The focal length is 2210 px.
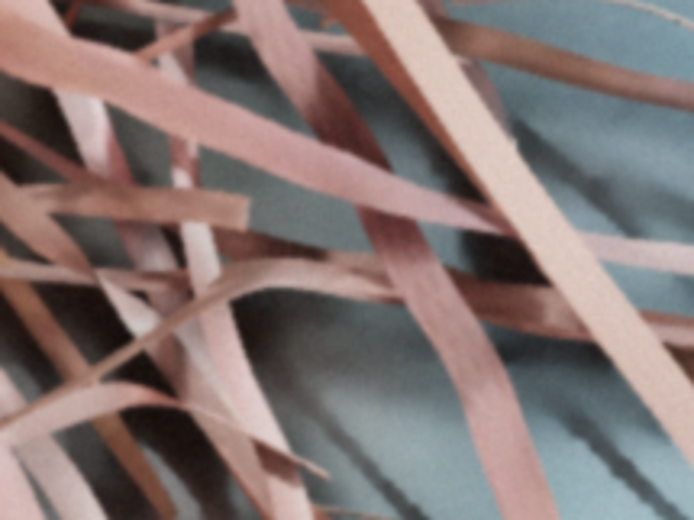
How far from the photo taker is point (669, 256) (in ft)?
1.029

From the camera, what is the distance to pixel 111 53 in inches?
12.73

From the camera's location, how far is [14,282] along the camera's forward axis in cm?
32.8

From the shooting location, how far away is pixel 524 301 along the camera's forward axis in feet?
1.008

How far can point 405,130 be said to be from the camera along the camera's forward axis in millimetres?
350

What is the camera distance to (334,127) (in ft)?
1.052

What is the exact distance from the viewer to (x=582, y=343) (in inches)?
13.31

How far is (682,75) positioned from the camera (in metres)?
0.357
